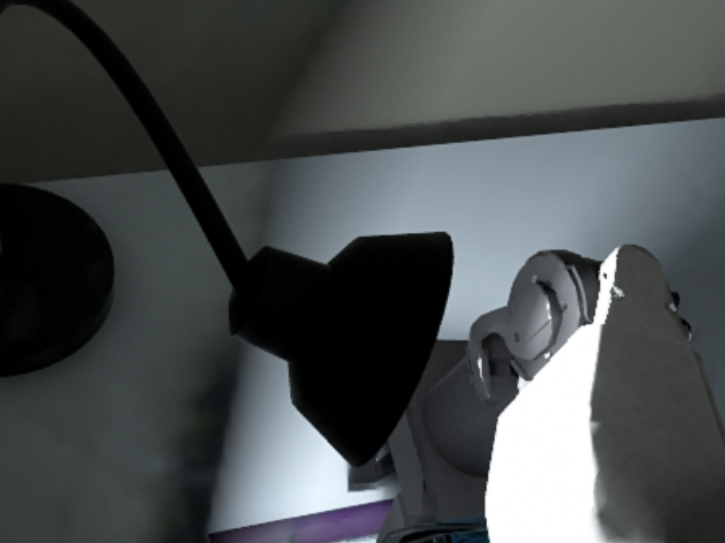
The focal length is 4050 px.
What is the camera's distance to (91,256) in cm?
225.9

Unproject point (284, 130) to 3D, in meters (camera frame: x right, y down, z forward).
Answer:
(-0.047, -0.084, 2.417)

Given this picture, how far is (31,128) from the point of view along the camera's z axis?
93.83 inches

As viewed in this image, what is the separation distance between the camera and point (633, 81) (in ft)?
7.98

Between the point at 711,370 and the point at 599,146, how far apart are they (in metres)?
0.18

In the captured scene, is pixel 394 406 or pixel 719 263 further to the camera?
pixel 719 263

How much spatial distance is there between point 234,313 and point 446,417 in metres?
0.24

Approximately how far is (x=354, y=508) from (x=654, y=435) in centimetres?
29.3

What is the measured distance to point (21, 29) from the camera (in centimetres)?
232.4

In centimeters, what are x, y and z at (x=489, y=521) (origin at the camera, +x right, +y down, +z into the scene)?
(6.0, 11.9, 193.2)

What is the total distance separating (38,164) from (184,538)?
1.117 ft

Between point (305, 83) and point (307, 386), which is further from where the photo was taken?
point (305, 83)

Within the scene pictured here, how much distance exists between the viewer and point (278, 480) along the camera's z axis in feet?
7.16

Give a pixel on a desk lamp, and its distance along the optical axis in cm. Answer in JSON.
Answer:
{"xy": [373, 305], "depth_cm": 180.7}

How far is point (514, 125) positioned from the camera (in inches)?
96.27

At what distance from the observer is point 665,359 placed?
192.9 centimetres

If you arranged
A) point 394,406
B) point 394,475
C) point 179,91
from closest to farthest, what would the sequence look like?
point 394,406 < point 394,475 < point 179,91

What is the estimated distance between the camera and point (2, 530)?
2154 mm
